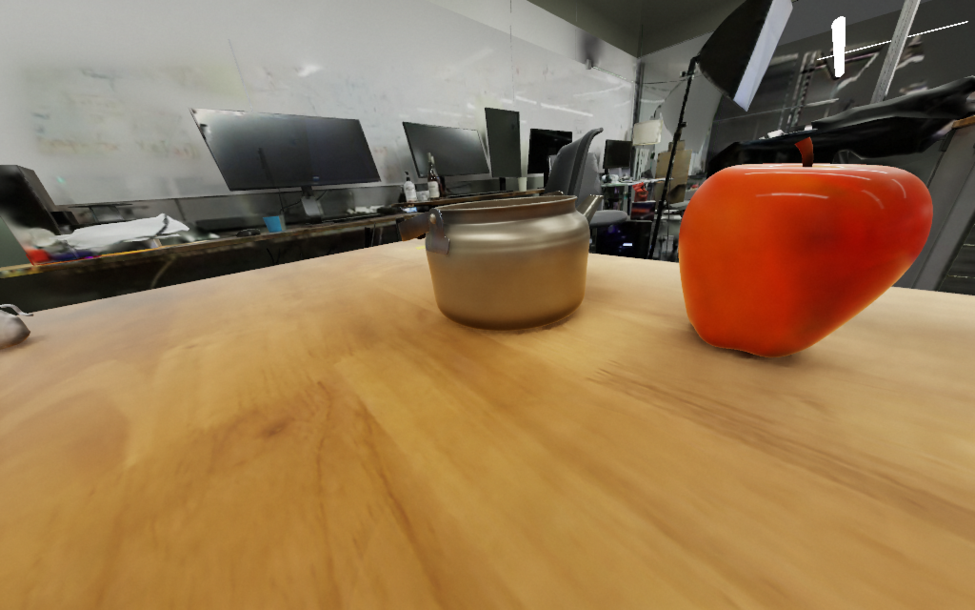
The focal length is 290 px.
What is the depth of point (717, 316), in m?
0.13
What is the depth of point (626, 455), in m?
0.09
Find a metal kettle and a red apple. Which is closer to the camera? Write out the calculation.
Metal kettle: pixel (548, 248), depth ≈ 15.5 cm
Red apple: pixel (750, 273), depth ≈ 11.2 cm
Depths: 11.2 < 15.5
Closer to the camera: red apple
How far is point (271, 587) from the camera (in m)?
0.07
